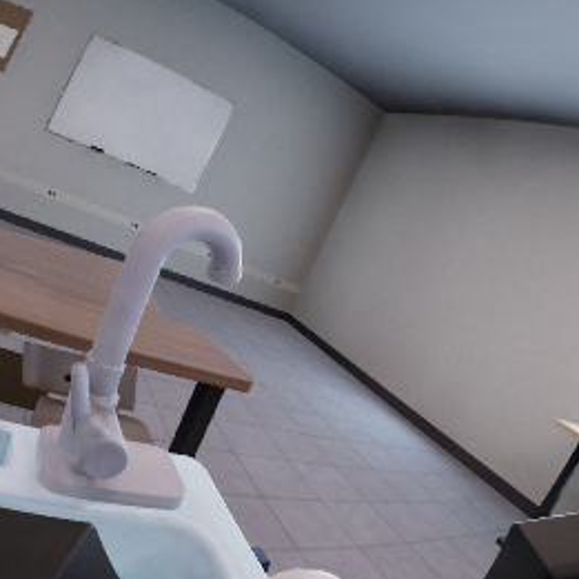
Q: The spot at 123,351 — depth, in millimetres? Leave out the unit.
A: 233
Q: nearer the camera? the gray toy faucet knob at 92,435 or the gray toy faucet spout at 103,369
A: gray toy faucet knob
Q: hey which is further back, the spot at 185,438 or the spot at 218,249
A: spot at 185,438
